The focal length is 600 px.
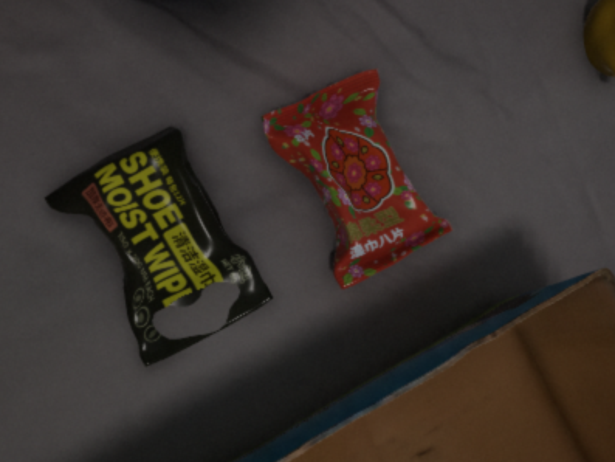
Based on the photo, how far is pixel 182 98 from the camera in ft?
1.269

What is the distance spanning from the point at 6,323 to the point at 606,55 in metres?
0.432

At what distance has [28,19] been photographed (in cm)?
37.9

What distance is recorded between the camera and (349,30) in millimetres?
418

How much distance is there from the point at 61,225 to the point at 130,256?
50 millimetres

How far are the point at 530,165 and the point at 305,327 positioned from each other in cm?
20.1

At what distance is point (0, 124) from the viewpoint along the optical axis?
0.362 meters

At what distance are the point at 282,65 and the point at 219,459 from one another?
253 millimetres

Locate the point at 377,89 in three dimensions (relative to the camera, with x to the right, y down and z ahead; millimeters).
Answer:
(46, -93, 396)

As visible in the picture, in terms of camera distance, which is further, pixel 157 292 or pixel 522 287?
pixel 522 287

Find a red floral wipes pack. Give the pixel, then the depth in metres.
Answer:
[386,231], 0.361 metres

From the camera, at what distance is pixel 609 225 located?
0.434 m

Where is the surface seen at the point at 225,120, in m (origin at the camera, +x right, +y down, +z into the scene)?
(-0.053, -0.071, 0.389)

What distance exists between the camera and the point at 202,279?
1.189 feet

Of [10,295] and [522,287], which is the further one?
[522,287]

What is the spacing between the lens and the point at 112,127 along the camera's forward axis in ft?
1.227

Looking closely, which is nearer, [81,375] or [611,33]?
[81,375]

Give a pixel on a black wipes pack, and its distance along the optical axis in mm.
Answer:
(115, 194), 345 mm

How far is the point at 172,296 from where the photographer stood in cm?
35.8
